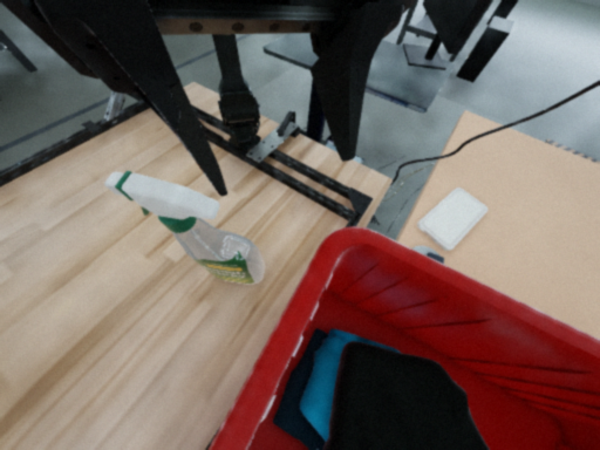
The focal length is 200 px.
Of the two, the white rectangular tray @ (444, 234) and the clear spray bottle @ (246, 257), which one is farther back?
a. the clear spray bottle
b. the white rectangular tray
=> b.
Point (475, 395) is how far from the camera?
a. 0.310 meters
b. 0.187 meters
c. 0.113 meters
d. 0.512 meters
=> a.
Given 0.64 meters, is the dark navy laundry cloth @ (293, 415) nearer the camera than that?
a. Yes
b. No
=> a.
Work out how far point (538, 249) is from the camera's viewpoint.
a. 0.447 meters
b. 0.205 meters
=> a.
Between point (518, 222) and point (159, 198), which is nearer the lens?
a. point (159, 198)
b. point (518, 222)
=> a.
what depth is point (196, 200) at
a. 0.187 meters
b. 0.402 meters
=> a.
